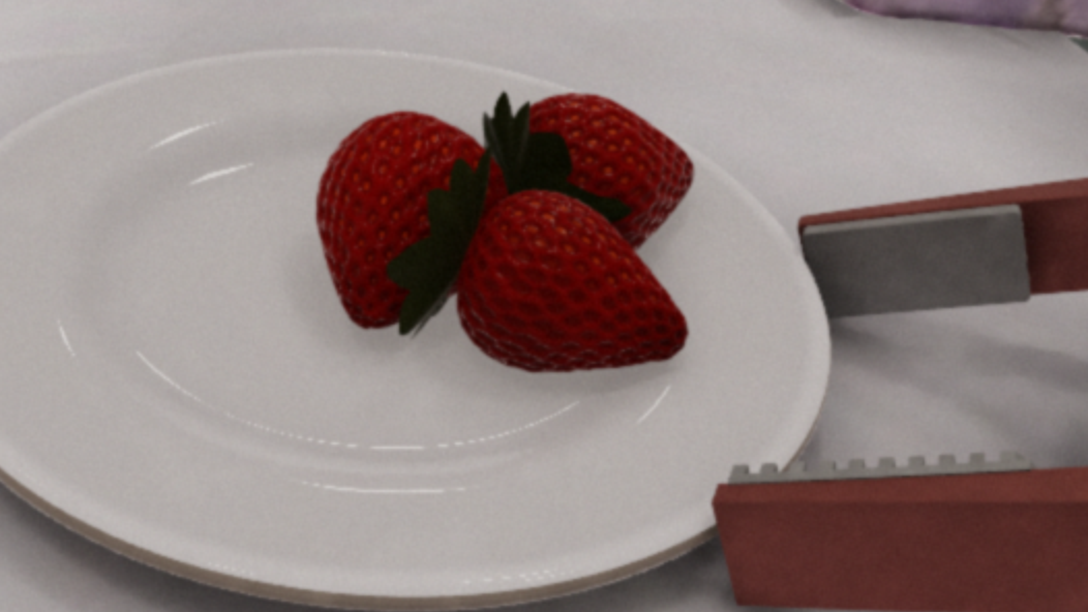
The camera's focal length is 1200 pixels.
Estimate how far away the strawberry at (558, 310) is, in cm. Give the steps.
Actual span ≈ 3.9 cm
Endpoints: (430, 228), (639, 363)
Span in the image = √((639 − 430)² + (363 − 228)²) = 249 px
Depth = focal length × actual span / span in the image = 1200 × 3.9 / 249 = 18.8 cm
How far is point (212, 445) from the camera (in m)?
0.165
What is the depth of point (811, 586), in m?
0.152
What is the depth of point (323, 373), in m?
0.188
